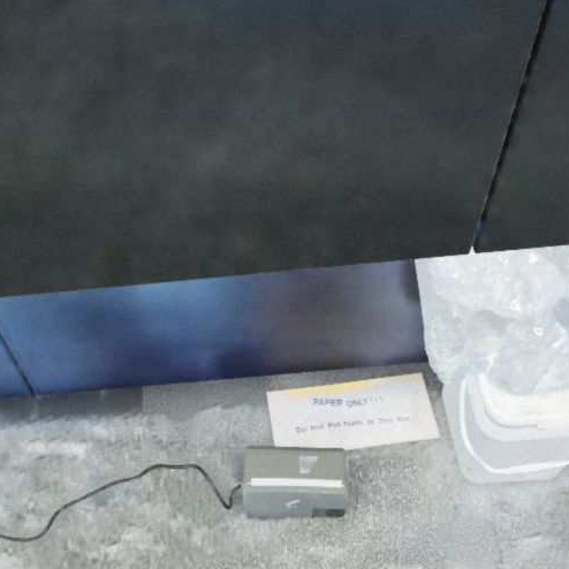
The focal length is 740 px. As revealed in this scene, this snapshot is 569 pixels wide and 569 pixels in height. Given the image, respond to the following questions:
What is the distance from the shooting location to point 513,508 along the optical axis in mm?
1145

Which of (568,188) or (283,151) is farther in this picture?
(568,188)

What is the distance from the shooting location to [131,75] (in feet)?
1.462

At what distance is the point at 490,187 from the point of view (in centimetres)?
56.0

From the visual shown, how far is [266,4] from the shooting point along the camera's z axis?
1.391 ft

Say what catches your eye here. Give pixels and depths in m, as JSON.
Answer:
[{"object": "bucket", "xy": [526, 444], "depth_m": 1.037}]

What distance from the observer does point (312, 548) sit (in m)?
1.102

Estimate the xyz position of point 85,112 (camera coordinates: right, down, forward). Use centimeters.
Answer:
(-12.2, -10.3, 46.1)

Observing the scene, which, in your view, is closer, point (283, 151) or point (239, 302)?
point (283, 151)

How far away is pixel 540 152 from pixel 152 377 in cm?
87.8

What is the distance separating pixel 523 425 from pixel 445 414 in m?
0.281

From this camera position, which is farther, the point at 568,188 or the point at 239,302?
the point at 239,302

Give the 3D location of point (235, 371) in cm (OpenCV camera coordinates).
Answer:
(-8.7, 15.3, 128.2)

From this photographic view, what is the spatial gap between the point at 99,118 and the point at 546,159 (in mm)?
296

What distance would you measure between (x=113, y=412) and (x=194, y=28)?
93.7 centimetres

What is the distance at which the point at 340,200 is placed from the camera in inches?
21.34

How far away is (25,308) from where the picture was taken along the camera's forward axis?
1.092 metres

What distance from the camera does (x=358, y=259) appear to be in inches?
23.34
